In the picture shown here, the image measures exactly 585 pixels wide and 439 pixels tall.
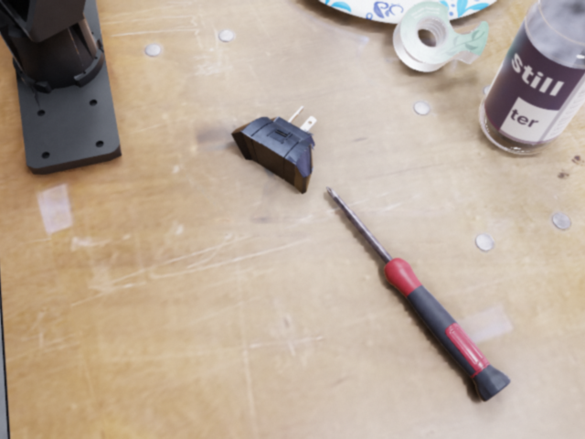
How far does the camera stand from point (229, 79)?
0.493 metres

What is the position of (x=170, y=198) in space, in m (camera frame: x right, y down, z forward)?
(-0.092, -0.015, 0.442)

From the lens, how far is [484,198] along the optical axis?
44.7 cm

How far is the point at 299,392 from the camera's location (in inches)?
15.01

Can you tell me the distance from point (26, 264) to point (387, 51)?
33.7 cm

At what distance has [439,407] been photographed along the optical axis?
379mm

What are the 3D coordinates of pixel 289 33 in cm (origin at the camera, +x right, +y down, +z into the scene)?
(-0.3, -16.4, 51.7)

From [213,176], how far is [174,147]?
41mm

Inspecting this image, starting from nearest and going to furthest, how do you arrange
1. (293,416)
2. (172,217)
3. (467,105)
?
(293,416) < (172,217) < (467,105)

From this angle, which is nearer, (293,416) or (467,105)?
(293,416)

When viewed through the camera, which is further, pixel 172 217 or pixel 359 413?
pixel 172 217

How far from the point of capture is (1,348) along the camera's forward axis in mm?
1128

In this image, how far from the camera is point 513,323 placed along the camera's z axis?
40.4cm

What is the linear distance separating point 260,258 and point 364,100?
16.4cm

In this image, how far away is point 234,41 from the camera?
512mm

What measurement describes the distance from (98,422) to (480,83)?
1.288 feet

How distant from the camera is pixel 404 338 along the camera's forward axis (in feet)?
1.307
